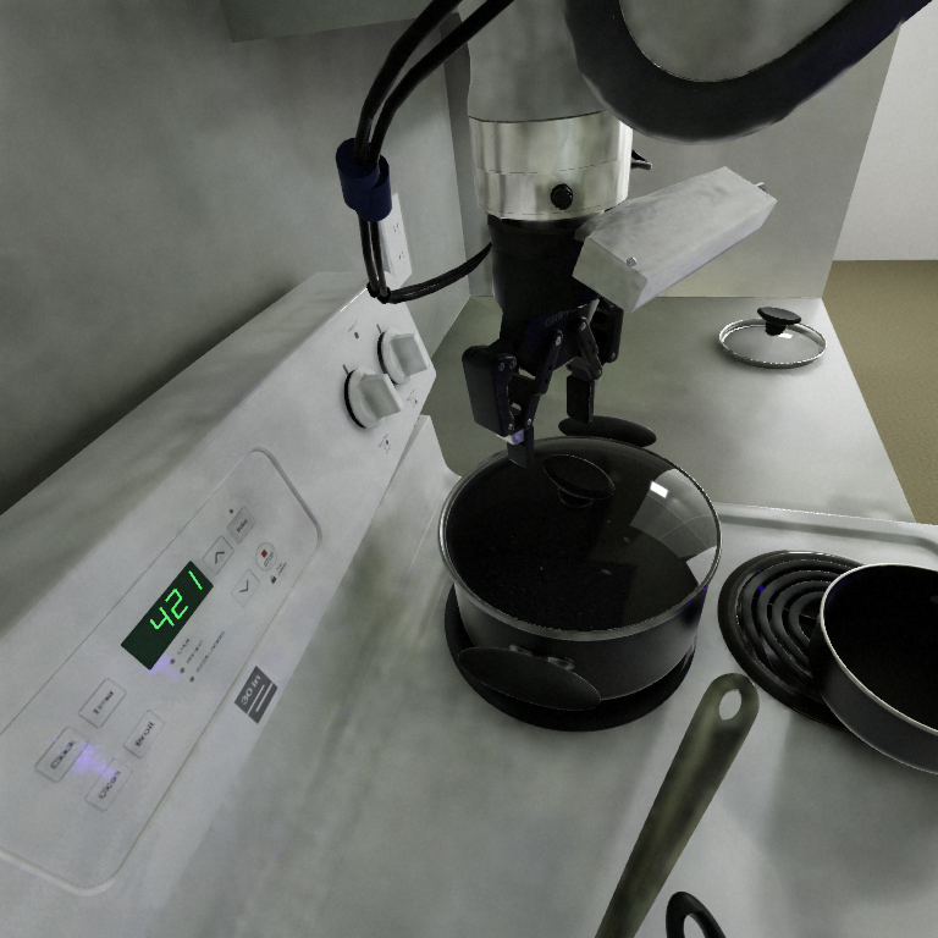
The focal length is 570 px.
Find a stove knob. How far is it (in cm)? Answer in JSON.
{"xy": [376, 391], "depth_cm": 47.6}
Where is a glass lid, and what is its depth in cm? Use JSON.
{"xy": [583, 502], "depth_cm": 45.1}
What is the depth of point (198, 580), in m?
0.329
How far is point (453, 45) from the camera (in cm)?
15.1
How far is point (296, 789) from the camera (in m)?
0.430
